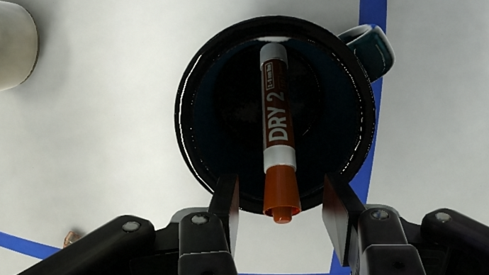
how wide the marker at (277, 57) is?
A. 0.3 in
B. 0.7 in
B.

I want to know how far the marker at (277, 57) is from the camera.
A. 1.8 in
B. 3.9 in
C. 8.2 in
C.

